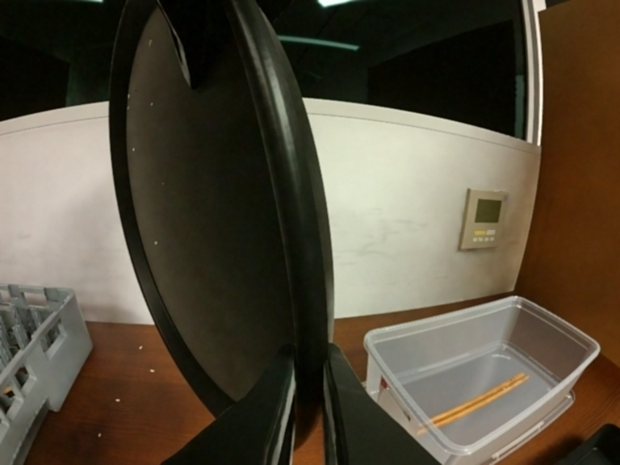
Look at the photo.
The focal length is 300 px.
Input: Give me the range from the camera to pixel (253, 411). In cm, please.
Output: 4.9 cm, roughly.
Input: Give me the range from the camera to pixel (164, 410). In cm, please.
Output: 29.3 cm, roughly.
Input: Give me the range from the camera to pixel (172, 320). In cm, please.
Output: 31.1 cm, roughly.
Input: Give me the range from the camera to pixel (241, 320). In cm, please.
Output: 14.9 cm, roughly.
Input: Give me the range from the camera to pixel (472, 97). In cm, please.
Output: 53.3 cm, roughly.
